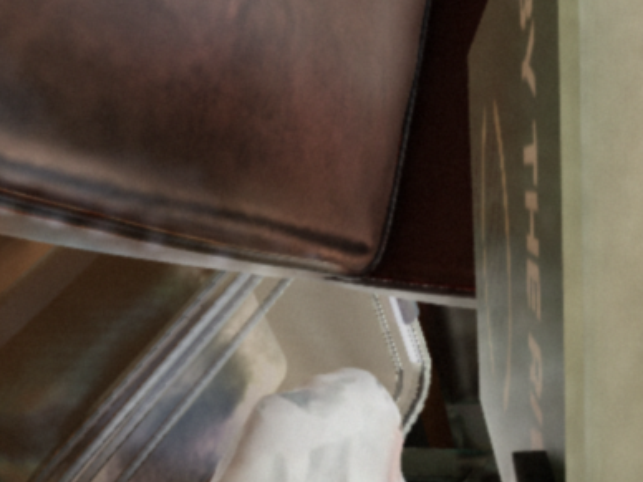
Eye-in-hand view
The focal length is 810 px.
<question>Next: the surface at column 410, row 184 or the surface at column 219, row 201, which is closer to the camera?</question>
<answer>surface at column 219, row 201</answer>
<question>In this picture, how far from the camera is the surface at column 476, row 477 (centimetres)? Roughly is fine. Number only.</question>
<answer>105</answer>
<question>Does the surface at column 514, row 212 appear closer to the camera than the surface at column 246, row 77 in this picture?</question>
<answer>Yes.</answer>
